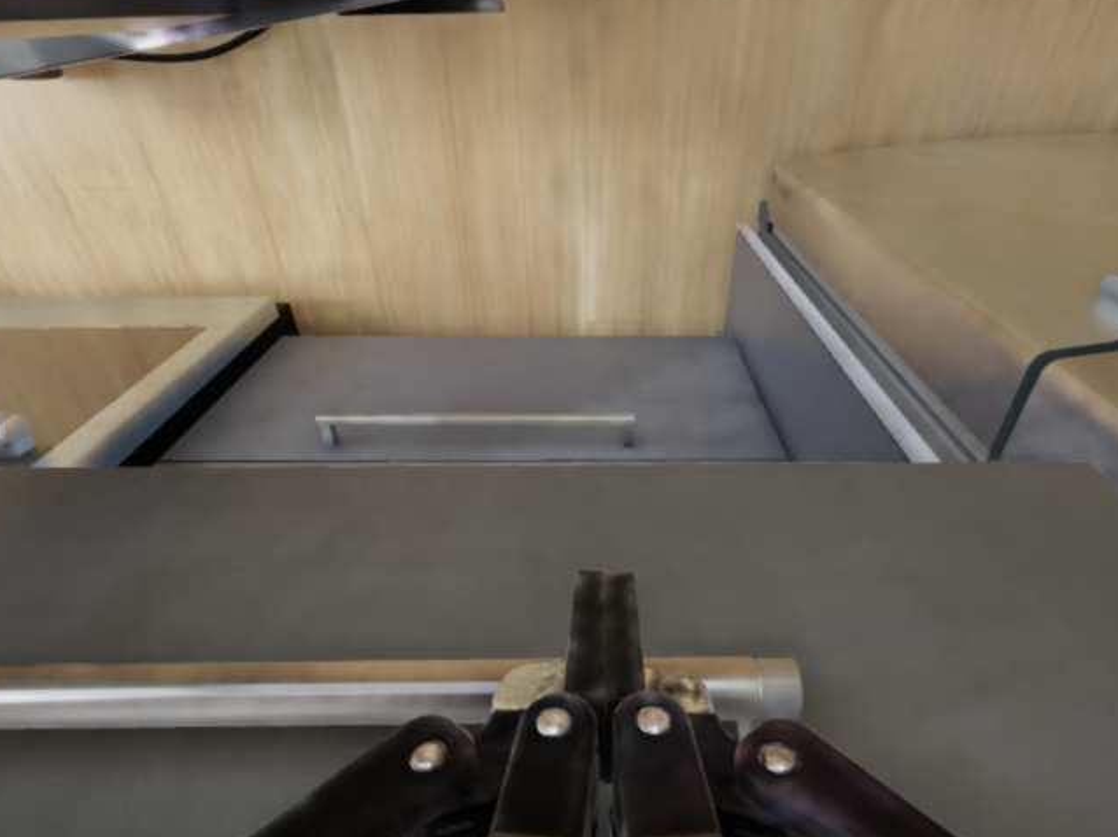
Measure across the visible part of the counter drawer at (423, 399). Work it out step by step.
Physical size ≈ 66.3 cm
Opposite edges: (220, 399), (760, 399)
Size in pixels = 760 − 220 = 540 px
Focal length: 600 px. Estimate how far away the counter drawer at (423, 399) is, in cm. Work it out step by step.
Depth = focal length × physical size ÷ size in pixels = 600 × 66.3 ÷ 540 = 73.7 cm
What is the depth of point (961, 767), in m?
0.146
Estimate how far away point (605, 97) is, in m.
0.776
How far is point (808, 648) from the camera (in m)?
0.175
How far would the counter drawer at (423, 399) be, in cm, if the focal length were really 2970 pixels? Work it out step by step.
Depth = focal length × physical size ÷ size in pixels = 2970 × 66.3 ÷ 540 = 364.6 cm
